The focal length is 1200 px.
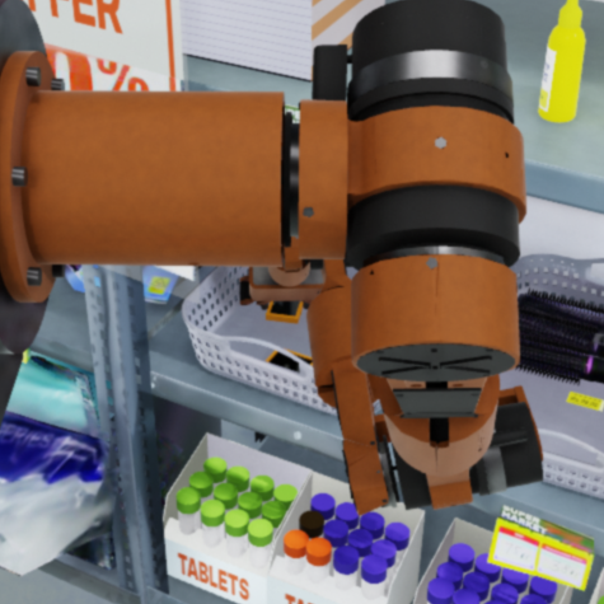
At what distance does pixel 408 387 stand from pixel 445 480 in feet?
0.914

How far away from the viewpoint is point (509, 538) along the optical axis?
1.248 metres

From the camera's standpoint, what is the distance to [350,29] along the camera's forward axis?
1.194 m

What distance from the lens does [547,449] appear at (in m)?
1.286

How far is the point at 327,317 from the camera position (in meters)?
1.005

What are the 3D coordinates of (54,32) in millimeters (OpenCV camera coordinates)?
(-247, -269, 1185)

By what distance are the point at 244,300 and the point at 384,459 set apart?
0.528 meters

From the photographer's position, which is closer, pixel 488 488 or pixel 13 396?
pixel 488 488

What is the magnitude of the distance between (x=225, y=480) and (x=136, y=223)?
1140 millimetres

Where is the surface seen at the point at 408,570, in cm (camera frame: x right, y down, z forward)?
(13.5, 34.1, 154.2)

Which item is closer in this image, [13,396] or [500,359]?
[500,359]

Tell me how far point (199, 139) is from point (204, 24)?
67.0 cm

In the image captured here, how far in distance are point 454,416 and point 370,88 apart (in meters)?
0.195

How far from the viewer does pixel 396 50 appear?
545 mm

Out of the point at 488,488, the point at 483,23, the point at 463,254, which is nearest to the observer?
the point at 463,254

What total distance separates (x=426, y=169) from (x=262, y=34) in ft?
2.156

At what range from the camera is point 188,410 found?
1745mm

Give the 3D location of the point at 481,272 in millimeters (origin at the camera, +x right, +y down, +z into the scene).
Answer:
(76, -13, 513)

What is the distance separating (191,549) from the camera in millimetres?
1585

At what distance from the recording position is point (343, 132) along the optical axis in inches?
20.83

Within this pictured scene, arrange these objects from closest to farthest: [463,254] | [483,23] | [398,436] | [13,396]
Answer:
[463,254] < [483,23] < [398,436] < [13,396]

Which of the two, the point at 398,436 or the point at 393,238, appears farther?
the point at 398,436

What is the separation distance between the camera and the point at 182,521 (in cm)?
158.2
